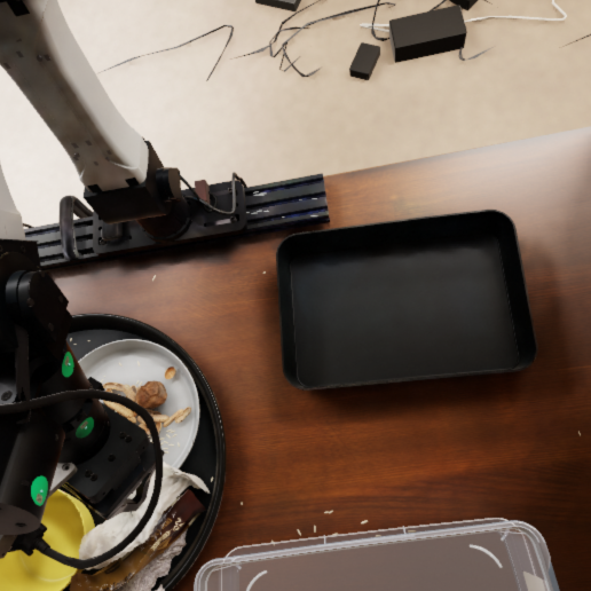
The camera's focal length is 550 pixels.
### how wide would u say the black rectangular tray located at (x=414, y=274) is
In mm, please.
186

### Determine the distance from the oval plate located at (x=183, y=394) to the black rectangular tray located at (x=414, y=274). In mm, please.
308

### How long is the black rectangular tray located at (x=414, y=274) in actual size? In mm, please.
275

